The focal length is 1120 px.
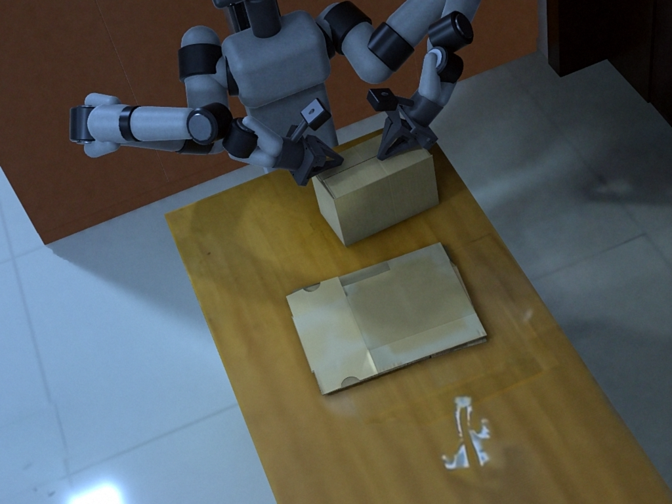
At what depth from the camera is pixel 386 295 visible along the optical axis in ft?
6.481

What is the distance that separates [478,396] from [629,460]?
0.852 ft

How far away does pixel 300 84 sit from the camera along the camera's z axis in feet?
7.436

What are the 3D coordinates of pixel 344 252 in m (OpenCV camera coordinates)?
(0.016, 0.002, 2.075)

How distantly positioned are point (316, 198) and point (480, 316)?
436 millimetres

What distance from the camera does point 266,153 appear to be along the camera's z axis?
192.7 cm

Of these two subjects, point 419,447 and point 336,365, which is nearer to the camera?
point 419,447

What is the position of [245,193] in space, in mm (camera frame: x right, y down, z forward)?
(-179, -115, 2218)

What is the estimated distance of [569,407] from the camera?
1.787 meters

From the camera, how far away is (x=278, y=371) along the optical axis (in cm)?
192.7

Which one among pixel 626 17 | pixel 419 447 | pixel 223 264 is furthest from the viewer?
pixel 626 17

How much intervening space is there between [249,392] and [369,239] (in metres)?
0.381

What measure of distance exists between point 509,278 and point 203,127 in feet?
1.948

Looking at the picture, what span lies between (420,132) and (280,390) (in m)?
0.505

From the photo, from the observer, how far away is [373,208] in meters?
2.043

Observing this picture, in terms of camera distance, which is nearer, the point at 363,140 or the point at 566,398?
the point at 566,398

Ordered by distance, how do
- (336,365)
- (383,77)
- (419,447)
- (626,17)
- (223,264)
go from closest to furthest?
1. (419,447)
2. (336,365)
3. (223,264)
4. (383,77)
5. (626,17)

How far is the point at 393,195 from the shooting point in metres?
2.044

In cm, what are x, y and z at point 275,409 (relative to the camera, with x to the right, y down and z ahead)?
(-10.2, 26.4, 187.6)

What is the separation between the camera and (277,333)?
6.495ft

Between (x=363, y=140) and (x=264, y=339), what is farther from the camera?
(x=363, y=140)

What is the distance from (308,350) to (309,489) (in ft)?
0.858

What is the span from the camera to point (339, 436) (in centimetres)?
182.3
